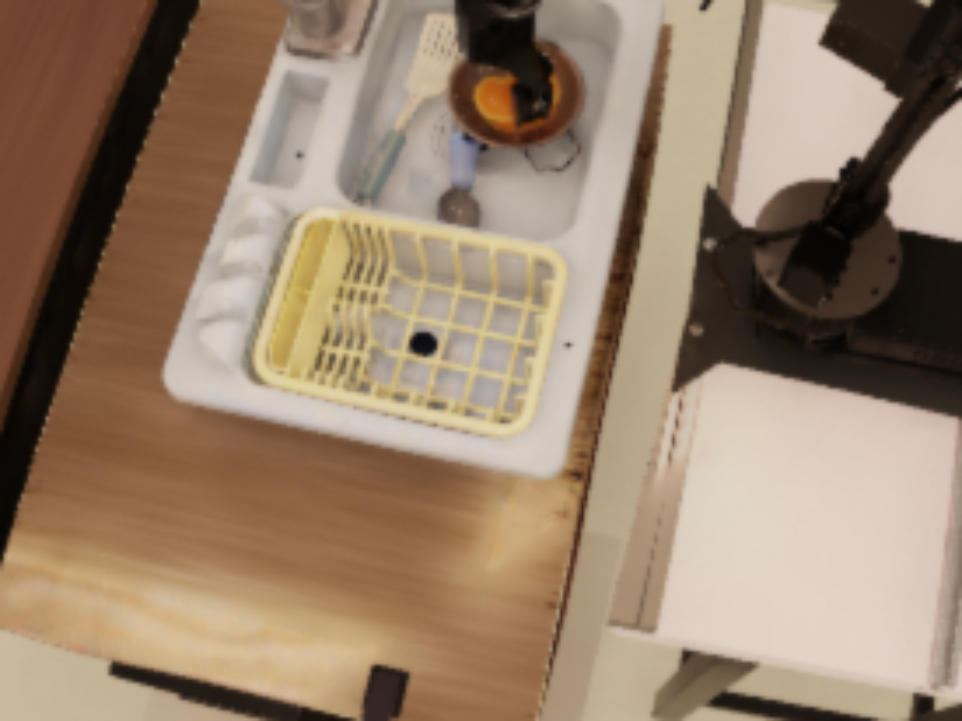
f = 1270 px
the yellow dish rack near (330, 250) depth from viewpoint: 32.7 inches
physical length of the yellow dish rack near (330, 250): 7.4 inches
